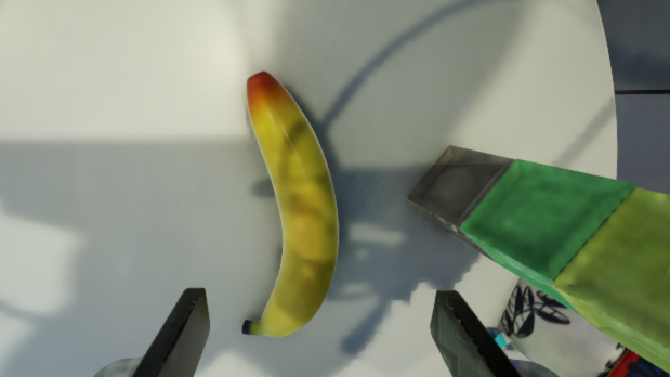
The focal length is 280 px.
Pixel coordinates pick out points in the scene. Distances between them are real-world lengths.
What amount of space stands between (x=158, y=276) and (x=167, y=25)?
151 mm

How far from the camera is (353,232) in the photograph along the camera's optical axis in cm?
21.9

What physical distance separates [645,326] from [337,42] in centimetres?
18.4

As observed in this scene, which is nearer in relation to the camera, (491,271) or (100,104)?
(100,104)

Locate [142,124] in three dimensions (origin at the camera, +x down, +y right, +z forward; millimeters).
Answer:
(-36, -109, 143)

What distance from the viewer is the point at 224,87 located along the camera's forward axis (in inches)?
6.04

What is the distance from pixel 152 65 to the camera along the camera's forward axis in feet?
0.448

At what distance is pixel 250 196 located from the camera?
179 millimetres

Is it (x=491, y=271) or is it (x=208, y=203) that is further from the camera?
(x=491, y=271)

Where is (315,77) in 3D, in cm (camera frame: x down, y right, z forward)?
(-7.0, -1.4, 17.2)

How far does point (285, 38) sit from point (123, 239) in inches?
6.13

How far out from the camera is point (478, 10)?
0.661 ft

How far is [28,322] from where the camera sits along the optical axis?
0.149 m

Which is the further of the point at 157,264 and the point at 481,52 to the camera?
the point at 481,52

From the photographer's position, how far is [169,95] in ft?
0.472

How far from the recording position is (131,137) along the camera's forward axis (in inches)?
5.60

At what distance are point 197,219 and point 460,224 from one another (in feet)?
0.543
